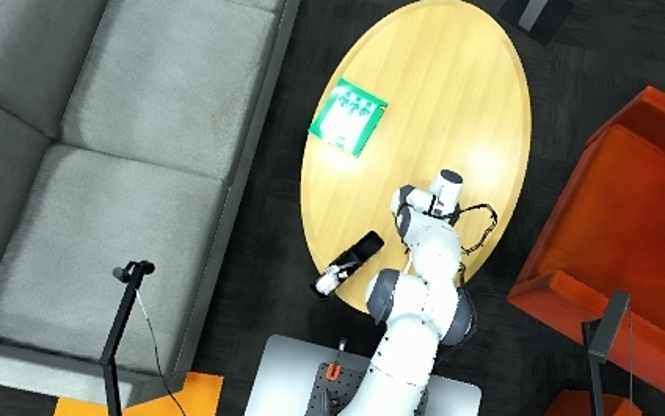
What depth does the camera see the black cutlery holder @ [370, 245] at? I need it in feet. Leave out the unit. Answer: 5.0
What's the range from the camera to the green book @ [359, 120]? I need it in feet. Leave out the unit. Answer: 5.4
Which is nearer to the camera, would you say: the spot at pixel [327, 388] or the spot at pixel [662, 208]? Answer: spot at pixel [327, 388]
